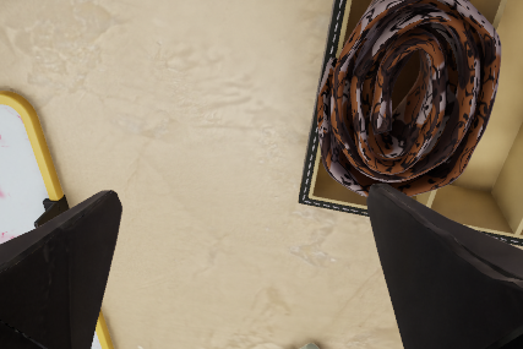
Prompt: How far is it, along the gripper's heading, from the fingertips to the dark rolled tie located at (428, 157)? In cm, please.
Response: 4.0 centimeters.

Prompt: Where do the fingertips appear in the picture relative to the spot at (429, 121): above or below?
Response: Below.

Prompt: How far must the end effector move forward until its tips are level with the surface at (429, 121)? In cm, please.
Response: 4.7 centimeters.

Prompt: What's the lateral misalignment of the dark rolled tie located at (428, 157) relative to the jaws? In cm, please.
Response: 8.7 centimeters right.

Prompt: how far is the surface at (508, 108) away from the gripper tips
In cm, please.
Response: 19.0 centimeters.

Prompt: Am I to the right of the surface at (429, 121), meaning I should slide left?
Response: No.

